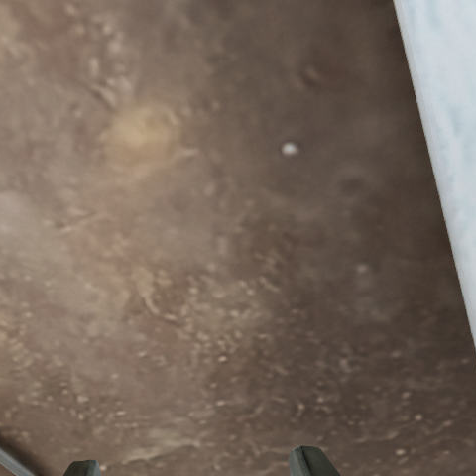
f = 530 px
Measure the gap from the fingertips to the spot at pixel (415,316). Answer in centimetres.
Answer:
Roughly 14.1 cm.
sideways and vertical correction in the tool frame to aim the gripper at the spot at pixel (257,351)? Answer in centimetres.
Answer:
It's 3.2 cm to the right and 6.3 cm down in the gripper's frame.
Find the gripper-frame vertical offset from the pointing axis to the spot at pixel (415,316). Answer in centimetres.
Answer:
For the arm to point straight at the spot at pixel (415,316), its up/down shift in the tool frame is 4.1 cm down.
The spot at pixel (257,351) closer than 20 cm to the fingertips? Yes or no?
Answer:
Yes.
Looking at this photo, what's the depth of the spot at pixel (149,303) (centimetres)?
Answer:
It's 21.6 cm away.
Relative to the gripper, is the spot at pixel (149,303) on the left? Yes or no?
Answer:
Yes.
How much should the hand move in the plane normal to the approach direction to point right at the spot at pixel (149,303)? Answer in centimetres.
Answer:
The sideways and vertical offset from the gripper's axis to the spot at pixel (149,303) is 1.3 cm to the left and 4.2 cm down.
